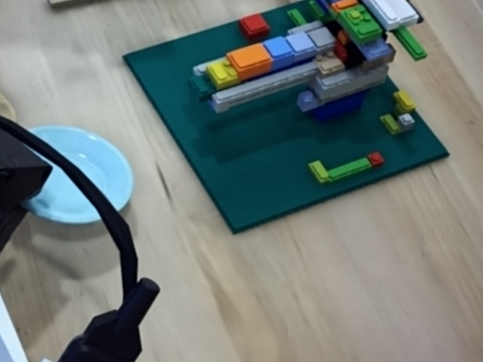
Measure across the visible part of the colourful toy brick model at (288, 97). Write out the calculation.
Actual size ≈ 16.8 cm
Edge pixels: (187, 161), (421, 15)
Apparent size = √((421 − 187)² + (161 − 15)²) = 276 px
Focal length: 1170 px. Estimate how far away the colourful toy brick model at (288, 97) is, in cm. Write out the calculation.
Distance = focal length × actual size ÷ apparent size = 1170 × 16.8 ÷ 276 = 71.2 cm
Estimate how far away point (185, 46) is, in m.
0.803
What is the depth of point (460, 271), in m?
0.707
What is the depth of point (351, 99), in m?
0.763
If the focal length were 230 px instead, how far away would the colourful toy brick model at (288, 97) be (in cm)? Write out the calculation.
Distance = focal length × actual size ÷ apparent size = 230 × 16.8 ÷ 276 = 14.0 cm
